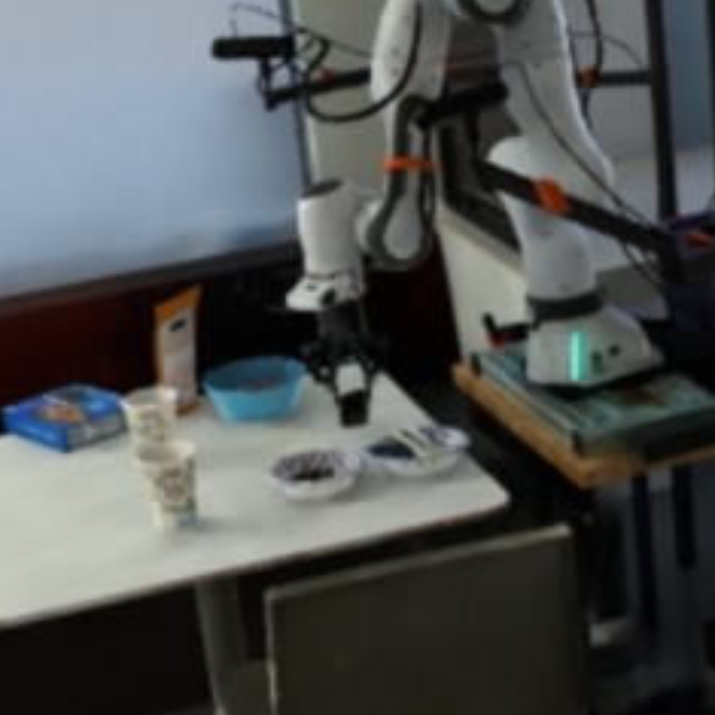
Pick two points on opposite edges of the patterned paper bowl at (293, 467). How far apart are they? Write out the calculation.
Real size ≈ 14.1 cm
Edge pixels: (271, 482), (365, 466)
Size in the image = √((365 − 271)² + (482 − 466)²) = 95 px
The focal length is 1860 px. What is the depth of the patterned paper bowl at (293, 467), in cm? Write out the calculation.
Depth = focal length × real size ÷ size in the image = 1860 × 14.1 ÷ 95 = 276.1 cm
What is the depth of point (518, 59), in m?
2.850
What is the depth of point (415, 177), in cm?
278.5
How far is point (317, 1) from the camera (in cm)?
390.2
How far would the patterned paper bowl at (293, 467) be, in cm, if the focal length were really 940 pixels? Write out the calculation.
Depth = focal length × real size ÷ size in the image = 940 × 14.1 ÷ 95 = 139.5 cm
